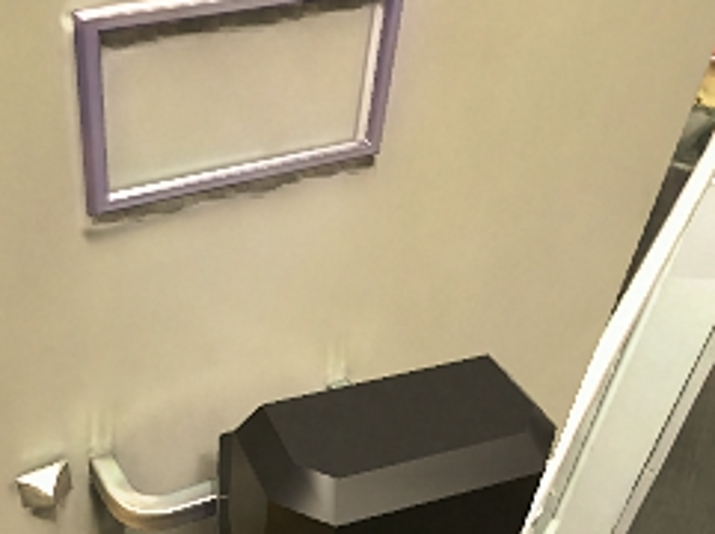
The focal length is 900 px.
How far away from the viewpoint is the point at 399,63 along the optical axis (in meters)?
0.251

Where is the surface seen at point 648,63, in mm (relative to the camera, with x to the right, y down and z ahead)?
(89, -63, 308)

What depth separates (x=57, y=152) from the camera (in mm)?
207

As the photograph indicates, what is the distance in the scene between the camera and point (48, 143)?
0.205 meters

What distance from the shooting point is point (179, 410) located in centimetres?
27.8

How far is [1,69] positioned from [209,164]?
6.1cm

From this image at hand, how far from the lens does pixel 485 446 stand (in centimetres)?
17.1

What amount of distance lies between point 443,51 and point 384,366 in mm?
115

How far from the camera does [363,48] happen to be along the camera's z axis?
9.52 inches

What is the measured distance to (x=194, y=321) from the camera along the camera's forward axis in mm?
261

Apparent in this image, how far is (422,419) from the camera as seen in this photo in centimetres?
17.4

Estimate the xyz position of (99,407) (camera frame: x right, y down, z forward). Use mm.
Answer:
(-77, 42, 259)

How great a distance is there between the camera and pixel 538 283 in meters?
0.345

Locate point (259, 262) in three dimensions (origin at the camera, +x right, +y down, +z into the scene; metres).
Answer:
(-0.029, -0.001, 0.262)
